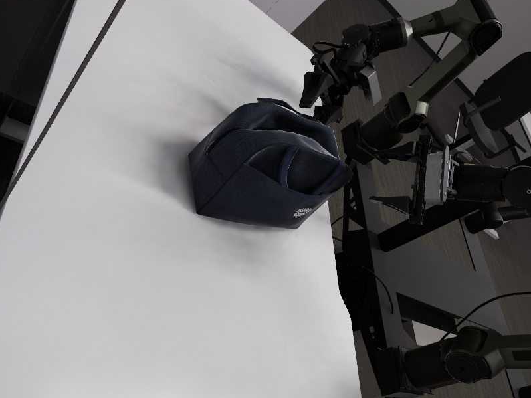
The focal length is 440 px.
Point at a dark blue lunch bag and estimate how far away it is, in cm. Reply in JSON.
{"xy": [264, 137], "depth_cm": 62.6}
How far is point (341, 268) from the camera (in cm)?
132.5
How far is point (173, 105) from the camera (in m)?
0.77
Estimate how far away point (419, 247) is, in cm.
125.7
